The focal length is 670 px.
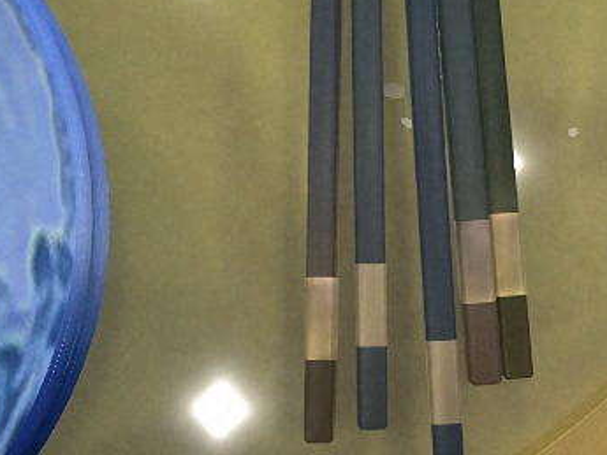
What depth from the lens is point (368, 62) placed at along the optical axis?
0.490 feet

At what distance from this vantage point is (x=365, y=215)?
0.483 ft

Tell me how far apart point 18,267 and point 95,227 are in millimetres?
20

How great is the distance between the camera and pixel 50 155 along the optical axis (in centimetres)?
13.2

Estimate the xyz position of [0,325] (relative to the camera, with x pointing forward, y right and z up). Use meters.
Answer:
(0.137, -0.060, -0.020)

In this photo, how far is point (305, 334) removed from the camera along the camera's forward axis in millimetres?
147

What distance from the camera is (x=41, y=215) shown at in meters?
0.135

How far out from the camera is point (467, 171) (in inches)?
5.79

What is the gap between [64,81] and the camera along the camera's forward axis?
125 mm

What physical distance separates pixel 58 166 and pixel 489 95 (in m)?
0.090

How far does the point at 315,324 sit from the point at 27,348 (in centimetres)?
5.7

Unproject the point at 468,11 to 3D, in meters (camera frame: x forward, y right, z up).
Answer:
(0.149, 0.037, 0.048)

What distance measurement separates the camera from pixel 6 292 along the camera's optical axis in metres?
0.138
